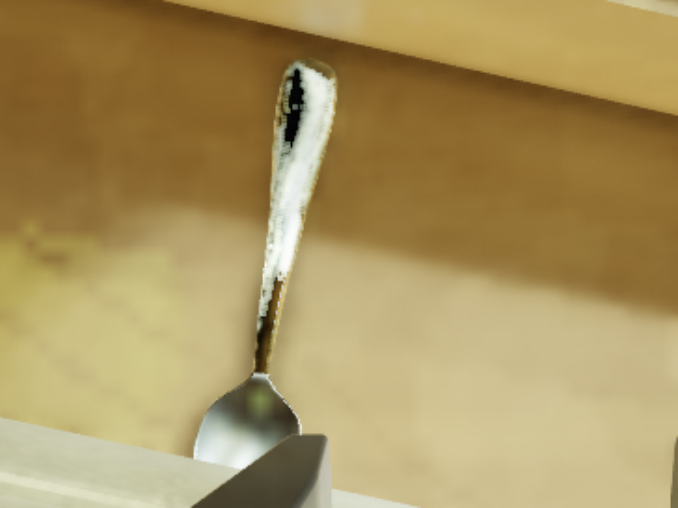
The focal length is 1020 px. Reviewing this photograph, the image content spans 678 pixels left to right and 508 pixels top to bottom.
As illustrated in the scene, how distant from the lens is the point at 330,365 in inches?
14.13

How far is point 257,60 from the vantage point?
1.157ft

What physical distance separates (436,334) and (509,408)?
0.037m

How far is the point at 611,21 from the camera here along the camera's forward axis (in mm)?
188

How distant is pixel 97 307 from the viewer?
362 millimetres

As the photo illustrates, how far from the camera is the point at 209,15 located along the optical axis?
353 mm

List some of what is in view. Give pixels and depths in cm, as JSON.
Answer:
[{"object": "silver spoon", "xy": [228, 440], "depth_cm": 36.1}]

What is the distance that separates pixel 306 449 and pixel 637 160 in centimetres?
27.4

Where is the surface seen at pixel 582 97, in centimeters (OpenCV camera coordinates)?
(8.3, -5.4, 34.7)

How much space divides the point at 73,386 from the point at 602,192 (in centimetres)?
19.8

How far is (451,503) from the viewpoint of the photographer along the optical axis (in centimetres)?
36.0

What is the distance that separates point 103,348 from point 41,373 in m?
0.024

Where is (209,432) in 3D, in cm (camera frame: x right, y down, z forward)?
(-4.5, 6.3, 35.9)

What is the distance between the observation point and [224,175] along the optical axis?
1.169 feet

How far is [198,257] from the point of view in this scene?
35.9cm
